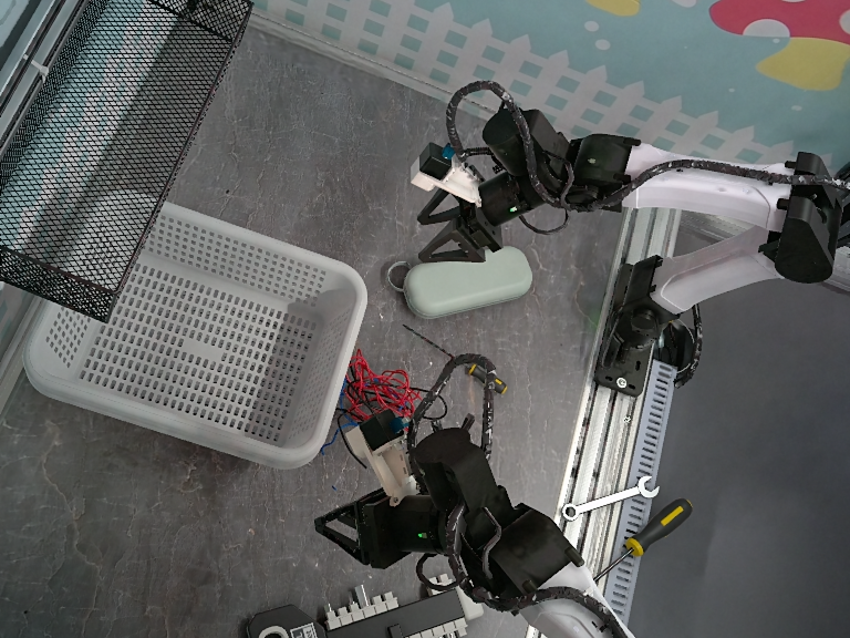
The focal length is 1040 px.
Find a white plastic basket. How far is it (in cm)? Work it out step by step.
Position in the image: (330, 300)
Edge pixels: (164, 427), (228, 222)
Apparent size = √((228 - 164)² + (427 - 222)²) = 215 px
Real size ≈ 27.0 cm
Distance from the camera = focal length · real size / apparent size = 1040 · 27.0 / 215 = 130.6 cm
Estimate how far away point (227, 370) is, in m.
1.350
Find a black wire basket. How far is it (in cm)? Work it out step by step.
Position in the image: (8, 278)
Edge pixels: (11, 86), (181, 167)
Apparent size = √((181 - 11)² + (167 - 86)²) = 188 px
Real size ≈ 16.4 cm
Distance from the camera = focal length · real size / apparent size = 1040 · 16.4 / 188 = 90.7 cm
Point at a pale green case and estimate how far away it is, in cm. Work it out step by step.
Position in the image: (460, 295)
Edge pixels: (404, 291), (532, 273)
Apparent size = √((532 - 404)² + (291 - 273)²) = 129 px
Real size ≈ 18.7 cm
Distance from the camera = focal length · real size / apparent size = 1040 · 18.7 / 129 = 150.8 cm
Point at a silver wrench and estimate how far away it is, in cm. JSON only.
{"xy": [631, 491], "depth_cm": 142.0}
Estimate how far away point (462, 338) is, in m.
1.456
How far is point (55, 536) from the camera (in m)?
1.231
